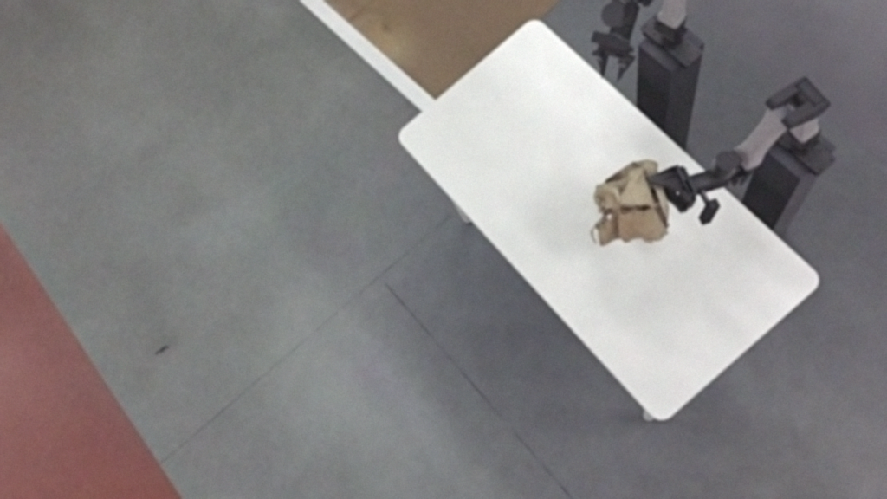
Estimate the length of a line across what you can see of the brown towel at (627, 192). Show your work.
Real span ≈ 20.6 cm
Opposite edges: (626, 165), (630, 241)
Span in the image = √((630 - 626)² + (241 - 165)²) = 76 px
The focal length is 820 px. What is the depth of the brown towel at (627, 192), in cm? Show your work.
Depth = focal length · real span / span in the image = 820 · 20.6 / 76 = 222.3 cm
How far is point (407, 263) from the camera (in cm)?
335.4
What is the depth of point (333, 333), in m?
3.336
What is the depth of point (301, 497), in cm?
317.2
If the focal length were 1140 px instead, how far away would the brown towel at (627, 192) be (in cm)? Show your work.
Depth = focal length · real span / span in the image = 1140 · 20.6 / 76 = 309.0 cm
